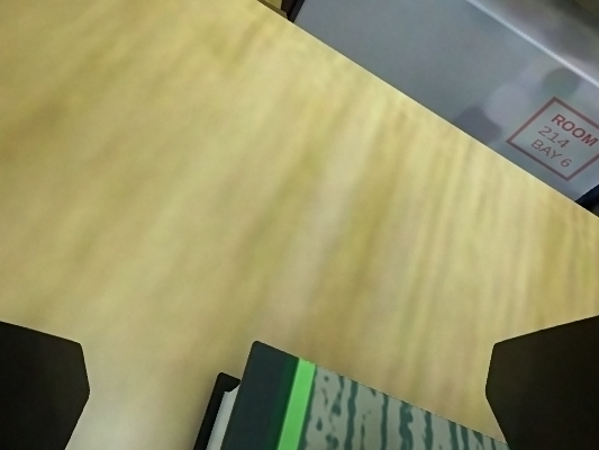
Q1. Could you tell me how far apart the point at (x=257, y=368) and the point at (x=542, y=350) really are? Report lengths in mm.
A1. Roughly 64 millimeters.

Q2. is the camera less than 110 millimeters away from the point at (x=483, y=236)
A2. No

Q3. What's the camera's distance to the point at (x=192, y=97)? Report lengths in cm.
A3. It's roughly 20.2 centimeters from the lens.

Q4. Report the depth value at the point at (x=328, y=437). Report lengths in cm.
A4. About 12.4 centimeters.

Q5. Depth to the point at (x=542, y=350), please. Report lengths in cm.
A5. Roughly 8.2 centimeters from the viewpoint.

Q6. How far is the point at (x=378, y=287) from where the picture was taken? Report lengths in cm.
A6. Around 19.2 centimeters.

